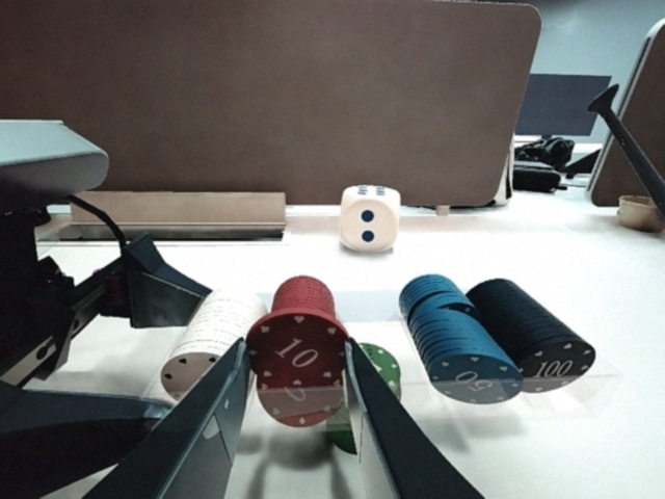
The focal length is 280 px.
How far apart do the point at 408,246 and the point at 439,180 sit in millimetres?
194

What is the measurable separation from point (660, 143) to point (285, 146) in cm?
71.7

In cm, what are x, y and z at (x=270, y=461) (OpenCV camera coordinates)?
(-3.5, 12.0, 16.2)

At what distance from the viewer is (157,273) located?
6.96 inches

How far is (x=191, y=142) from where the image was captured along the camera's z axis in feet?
1.631

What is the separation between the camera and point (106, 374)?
213 millimetres

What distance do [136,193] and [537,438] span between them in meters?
0.605

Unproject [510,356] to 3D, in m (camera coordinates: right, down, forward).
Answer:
(0.085, 0.051, 0.135)

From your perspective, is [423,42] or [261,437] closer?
[261,437]

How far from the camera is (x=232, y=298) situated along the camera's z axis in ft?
0.492

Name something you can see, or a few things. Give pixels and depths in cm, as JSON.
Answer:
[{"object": "red chip", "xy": [310, 341], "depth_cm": 10.0}, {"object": "beige bowl", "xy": [636, 211], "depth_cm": 51.2}, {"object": "white cube", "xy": [363, 233], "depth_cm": 39.9}]

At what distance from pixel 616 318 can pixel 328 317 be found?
0.347 metres

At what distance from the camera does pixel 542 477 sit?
6.17 inches

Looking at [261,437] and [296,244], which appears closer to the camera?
[261,437]

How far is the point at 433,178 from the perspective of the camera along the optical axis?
549 mm

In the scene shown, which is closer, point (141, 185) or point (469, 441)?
point (469, 441)

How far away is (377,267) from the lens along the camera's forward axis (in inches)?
14.74

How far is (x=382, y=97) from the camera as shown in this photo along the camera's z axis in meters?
0.484
